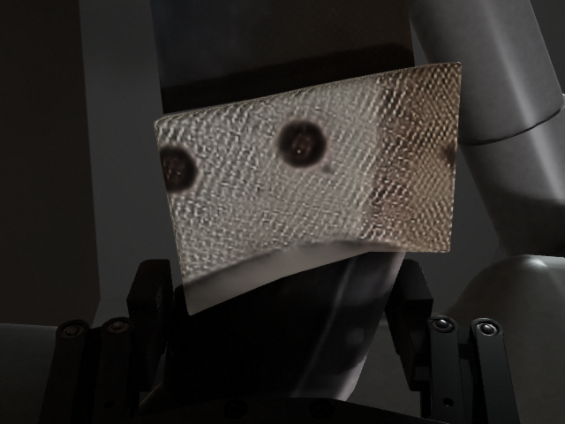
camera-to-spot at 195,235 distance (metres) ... 0.131
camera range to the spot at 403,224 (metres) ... 0.134
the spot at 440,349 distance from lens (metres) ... 0.124
